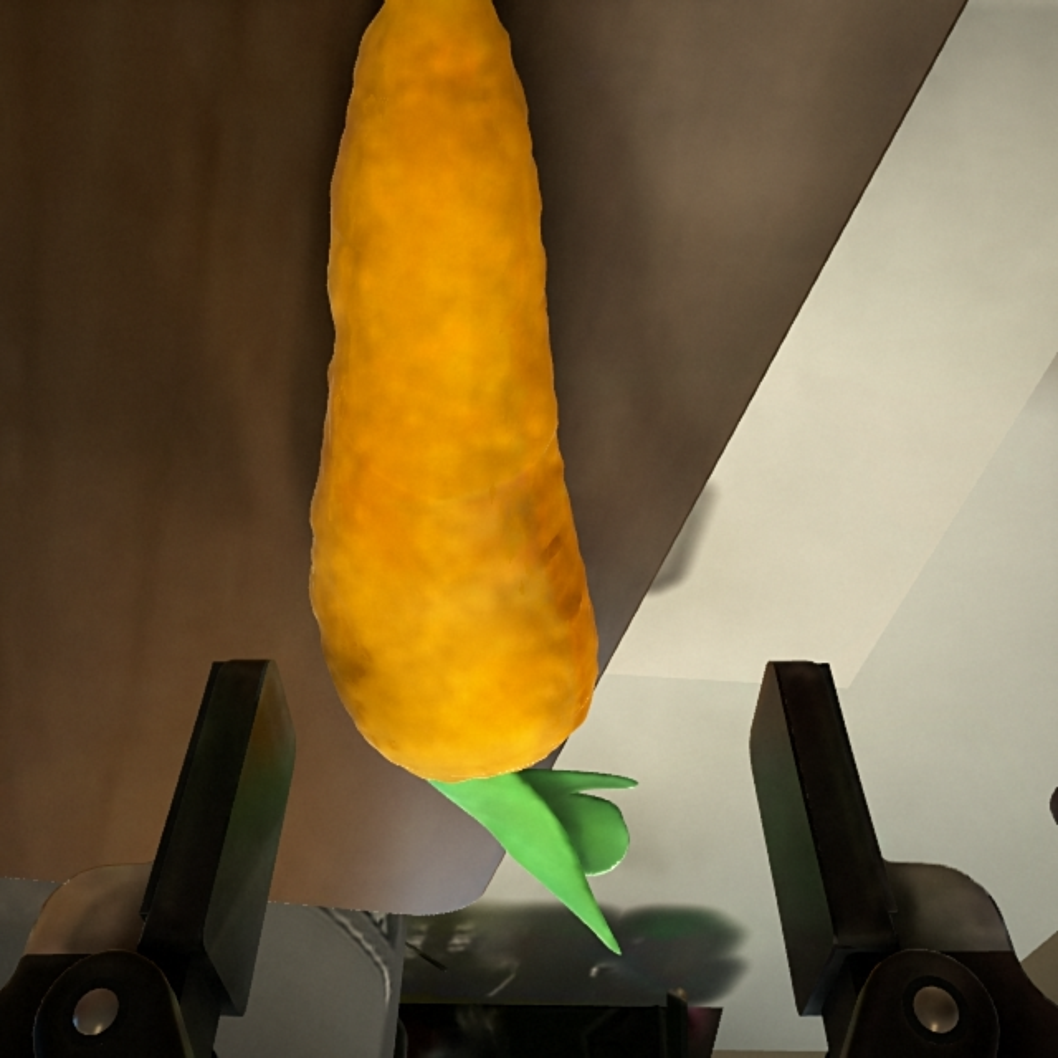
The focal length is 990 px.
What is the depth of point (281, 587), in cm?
16.9
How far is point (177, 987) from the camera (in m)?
0.100
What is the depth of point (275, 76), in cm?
11.1
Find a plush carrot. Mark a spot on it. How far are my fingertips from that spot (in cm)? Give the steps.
Where the fingertips would meet: at (521, 664), depth ≈ 13.9 cm
Plush carrot: at (414, 382), depth ≈ 11.0 cm
Ahead = object depth - fingertip depth = 11.0 - 13.9 = -2.9 cm
Right of the fingertips ≈ -1.2 cm
Down from the fingertips ≈ -3.5 cm
Straight-line distance = √(ahead² + right² + down²) = √((-2.9)² + (-1.2)² + (-3.5)²) = 4.7 cm
